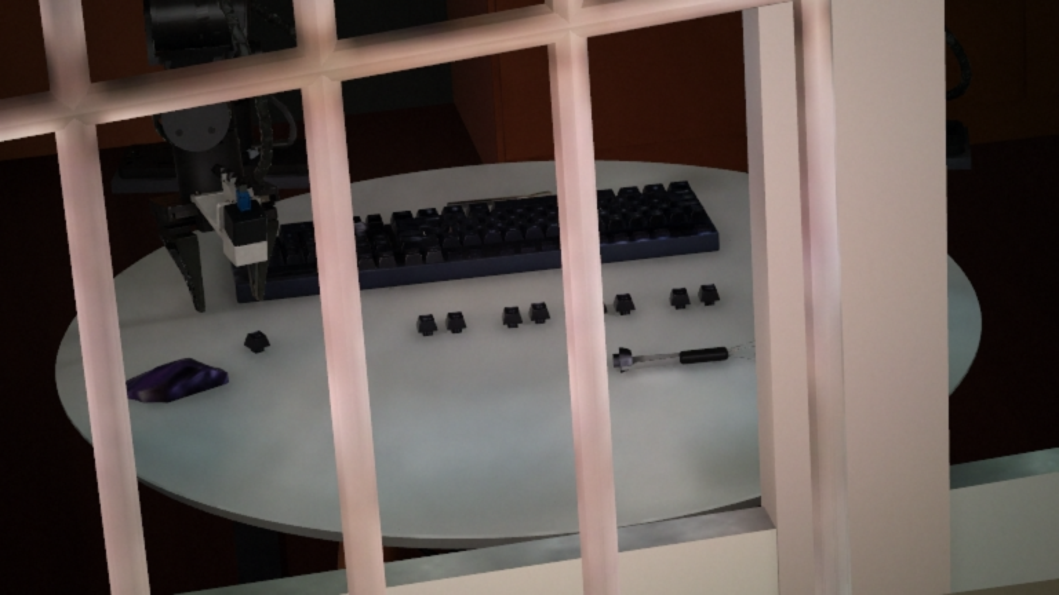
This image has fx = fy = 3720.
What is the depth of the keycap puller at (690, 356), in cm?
320.0
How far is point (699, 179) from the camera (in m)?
3.559
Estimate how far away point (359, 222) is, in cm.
344.0
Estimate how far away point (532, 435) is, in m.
3.047
